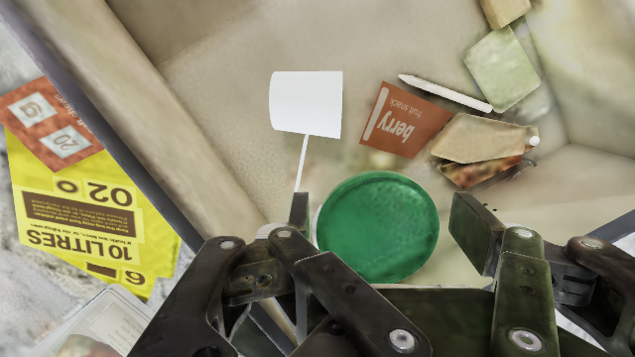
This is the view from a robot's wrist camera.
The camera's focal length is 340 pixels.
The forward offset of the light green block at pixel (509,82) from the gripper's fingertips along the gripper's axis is 0.121 meters.
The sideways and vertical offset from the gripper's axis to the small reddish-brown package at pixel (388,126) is 0.030 meters to the right and 0.013 meters up.
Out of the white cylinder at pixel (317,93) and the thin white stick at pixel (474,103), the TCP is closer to the white cylinder.
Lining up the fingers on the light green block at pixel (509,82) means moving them 0.122 meters to the right and 0.048 meters up.
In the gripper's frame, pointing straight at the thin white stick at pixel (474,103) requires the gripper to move up.
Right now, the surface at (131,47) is 0.216 meters from the gripper tips.
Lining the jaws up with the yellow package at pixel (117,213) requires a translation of 0.209 meters to the left and 0.066 meters down.
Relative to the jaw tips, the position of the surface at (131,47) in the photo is higher.
